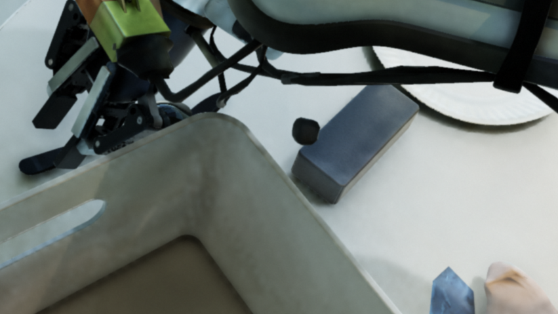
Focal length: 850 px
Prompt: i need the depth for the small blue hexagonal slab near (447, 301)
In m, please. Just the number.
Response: 0.712

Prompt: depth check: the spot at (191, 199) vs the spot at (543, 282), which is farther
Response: spot at (543, 282)

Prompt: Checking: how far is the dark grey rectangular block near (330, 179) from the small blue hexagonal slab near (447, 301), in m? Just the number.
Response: 0.139

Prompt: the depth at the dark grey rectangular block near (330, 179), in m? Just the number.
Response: 0.719

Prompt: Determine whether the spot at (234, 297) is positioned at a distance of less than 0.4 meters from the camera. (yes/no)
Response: No.

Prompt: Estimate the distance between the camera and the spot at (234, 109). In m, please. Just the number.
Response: 0.776

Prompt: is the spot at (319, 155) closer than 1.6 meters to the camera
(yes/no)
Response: Yes.

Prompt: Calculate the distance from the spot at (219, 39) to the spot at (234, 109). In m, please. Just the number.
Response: 0.084

